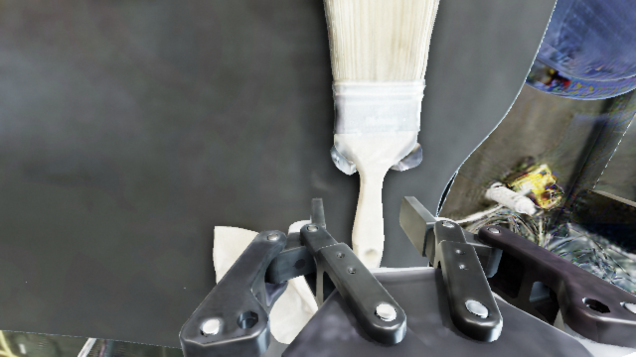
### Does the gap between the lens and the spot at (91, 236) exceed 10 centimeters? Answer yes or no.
Yes.

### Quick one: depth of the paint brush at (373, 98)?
The depth is 15.7 centimeters.

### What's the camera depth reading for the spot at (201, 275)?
Looks like 21.7 centimeters.

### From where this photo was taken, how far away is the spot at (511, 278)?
The spot at (511, 278) sits about 11.6 centimeters away.

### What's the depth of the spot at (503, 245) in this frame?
About 11.0 centimeters.

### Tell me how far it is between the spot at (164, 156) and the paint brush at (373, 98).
approx 15.1 centimeters

